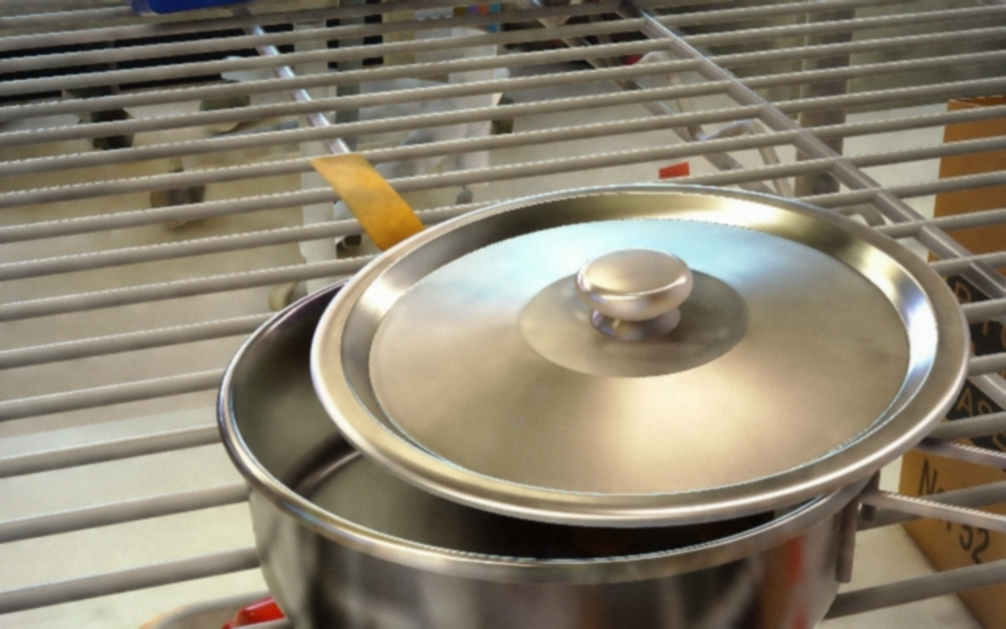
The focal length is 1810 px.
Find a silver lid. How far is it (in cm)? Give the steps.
Position in the image: (453, 362)
Edge pixels: (310, 356), (970, 356)
Size in pixels = 970 − 310 = 660 px
Real size ≈ 9.7 cm
Depth = focal length × real size / size in pixels = 1810 × 9.7 / 660 = 26.6 cm
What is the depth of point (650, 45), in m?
0.512
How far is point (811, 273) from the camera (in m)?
0.288
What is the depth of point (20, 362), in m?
0.340
